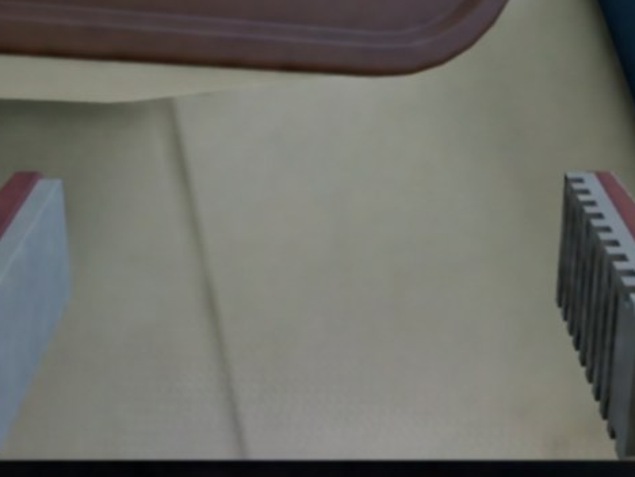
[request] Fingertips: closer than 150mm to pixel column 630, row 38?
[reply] No.
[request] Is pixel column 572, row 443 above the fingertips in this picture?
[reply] No.
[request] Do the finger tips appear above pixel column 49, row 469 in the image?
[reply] Yes.
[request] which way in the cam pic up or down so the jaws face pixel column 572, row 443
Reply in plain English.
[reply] Move down in the image.
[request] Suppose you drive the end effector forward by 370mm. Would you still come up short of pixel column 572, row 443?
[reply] No.
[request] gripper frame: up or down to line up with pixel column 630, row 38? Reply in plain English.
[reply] Go down.
